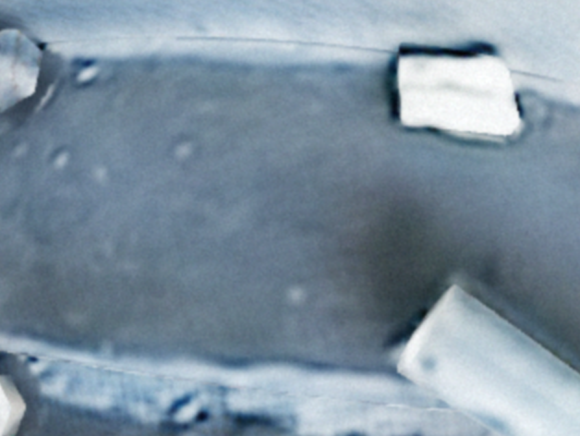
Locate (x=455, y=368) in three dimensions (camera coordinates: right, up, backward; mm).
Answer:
(24, -22, -72)

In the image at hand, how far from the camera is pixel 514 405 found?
0.071 meters

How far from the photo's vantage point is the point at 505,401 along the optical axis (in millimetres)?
71

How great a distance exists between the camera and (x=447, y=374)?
0.072 metres

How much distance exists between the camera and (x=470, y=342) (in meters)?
0.071

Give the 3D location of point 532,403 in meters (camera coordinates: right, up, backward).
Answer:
(0.037, -0.028, -0.070)

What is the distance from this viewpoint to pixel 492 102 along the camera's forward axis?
9.8 cm

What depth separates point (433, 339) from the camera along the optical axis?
0.072m

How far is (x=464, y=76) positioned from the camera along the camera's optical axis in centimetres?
10.0

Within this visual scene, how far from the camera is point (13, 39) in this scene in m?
0.101
